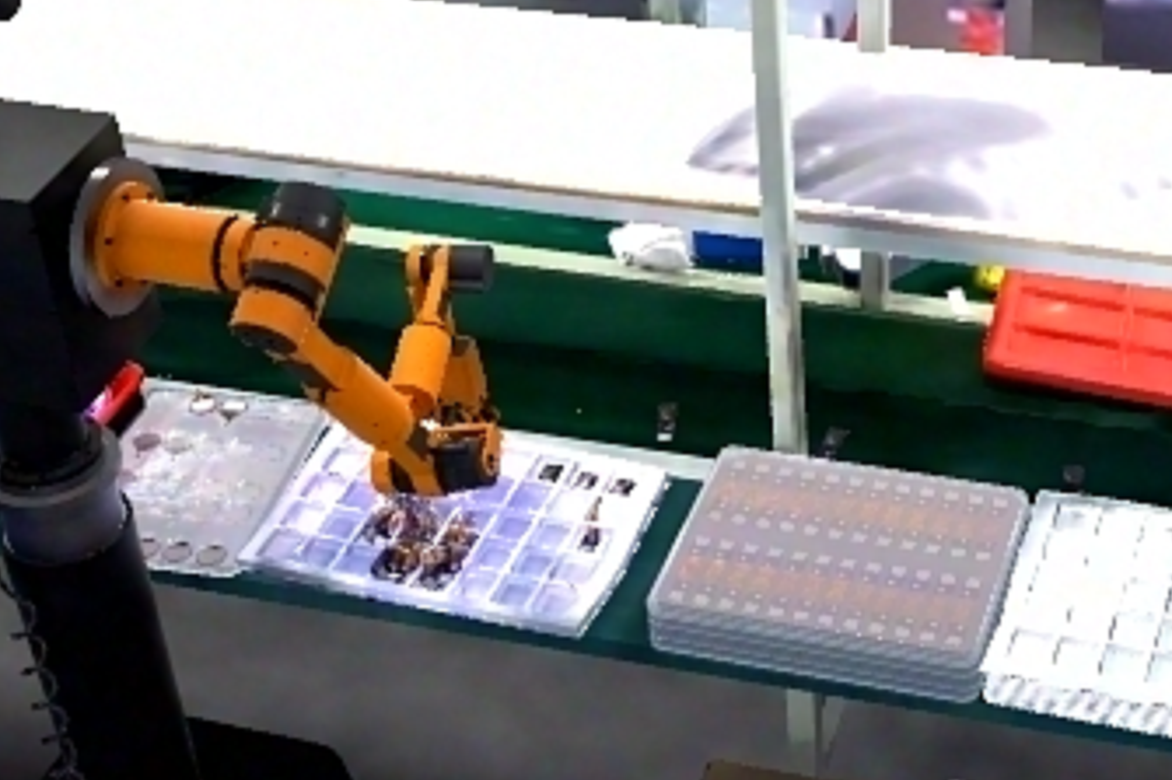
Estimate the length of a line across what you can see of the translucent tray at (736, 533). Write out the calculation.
Real size ≈ 40.2 cm
Edge pixels: (686, 522), (1003, 576)
Size in the image = √((1003 − 686)² + (576 − 522)²) = 322 px
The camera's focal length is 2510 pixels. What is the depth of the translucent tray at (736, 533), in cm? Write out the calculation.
Depth = focal length × real size / size in the image = 2510 × 40.2 / 322 = 313.4 cm
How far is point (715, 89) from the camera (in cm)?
328.8
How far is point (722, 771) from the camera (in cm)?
319.4
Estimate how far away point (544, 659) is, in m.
4.157
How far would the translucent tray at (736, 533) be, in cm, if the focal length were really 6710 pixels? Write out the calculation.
Depth = focal length × real size / size in the image = 6710 × 40.2 / 322 = 837.7 cm
